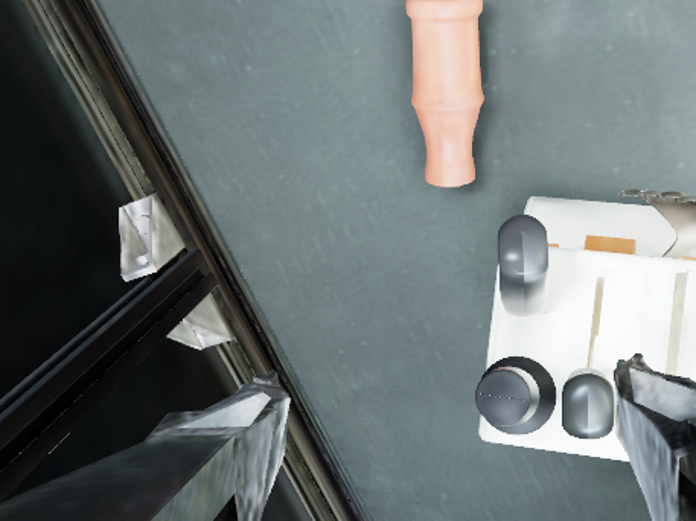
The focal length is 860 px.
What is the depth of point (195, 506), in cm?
10.5
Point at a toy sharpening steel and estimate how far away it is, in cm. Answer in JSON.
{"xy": [515, 402], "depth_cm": 21.8}
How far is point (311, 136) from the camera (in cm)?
38.4
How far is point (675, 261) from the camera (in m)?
0.267
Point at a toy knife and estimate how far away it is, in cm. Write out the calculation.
Position in the image: (526, 297)
Endpoints: (498, 265), (548, 265)
Span in pixels = 548 - 498 = 50 px
Real span ≈ 1.3 cm
Depth = focal length * real span / span in pixels = 860 * 1.3 / 50 = 22.4 cm
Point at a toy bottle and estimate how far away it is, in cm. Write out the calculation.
Position in the image: (434, 61)
Endpoints: (412, 88), (480, 87)
Span in pixels = sqrt((480 - 412)^2 + (88 - 87)^2) = 68 px
Real span ≈ 2.7 cm
Depth = focal length * real span / span in pixels = 860 * 2.7 / 68 = 34.1 cm
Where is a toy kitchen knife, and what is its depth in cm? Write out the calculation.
Position in the image: (587, 413)
Endpoints: (561, 387), (613, 387)
Span in pixels = 613 - 561 = 52 px
Real span ≈ 1.3 cm
Depth = focal length * real span / span in pixels = 860 * 1.3 / 52 = 21.5 cm
